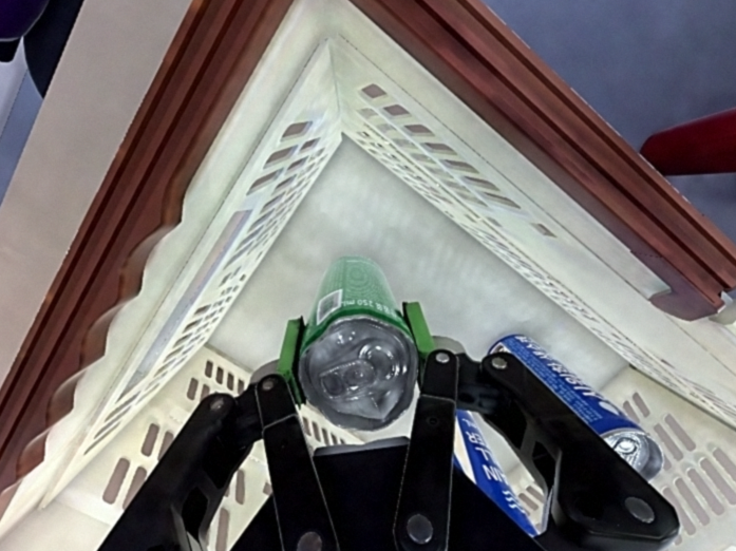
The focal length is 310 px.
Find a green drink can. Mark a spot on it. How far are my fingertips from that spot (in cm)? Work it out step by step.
Where the fingertips would meet: at (354, 323), depth ≈ 16.4 cm
Green drink can: at (370, 360), depth ≈ 12.3 cm
Forward = object depth − fingertip depth = 12.3 − 16.4 = -4.1 cm
Right of the fingertips ≈ 0.6 cm
Down from the fingertips ≈ 1.0 cm
Straight-line distance = √(forward² + right² + down²) = √((-4.1)² + 0.6² + 1.0²) = 4.3 cm
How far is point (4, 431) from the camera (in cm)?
8.8
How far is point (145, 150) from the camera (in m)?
0.069
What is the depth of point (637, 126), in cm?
106.2
